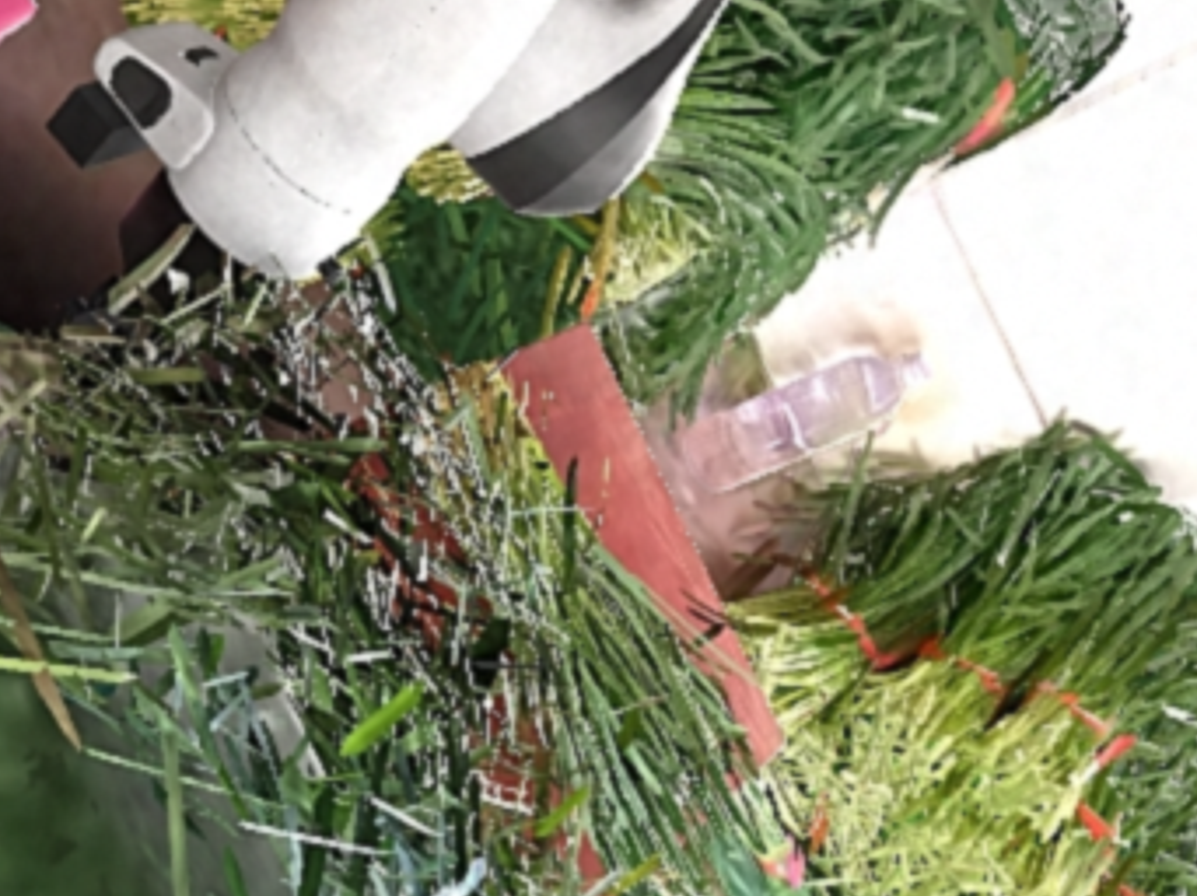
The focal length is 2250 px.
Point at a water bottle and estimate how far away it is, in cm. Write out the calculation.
Pixel: (852, 404)
Edge pixels: (690, 466), (904, 374)
Size in the image = sqrt((904 - 690)**2 + (466 - 374)**2) = 233 px
Real size ~ 22.5 cm
Distance = focal length * real size / size in the image = 2250 * 22.5 / 233 = 217.3 cm
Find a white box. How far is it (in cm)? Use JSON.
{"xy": [1146, 274], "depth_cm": 201.5}
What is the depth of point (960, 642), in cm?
199.0
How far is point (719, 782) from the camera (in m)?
1.50
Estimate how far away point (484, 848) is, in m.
0.86
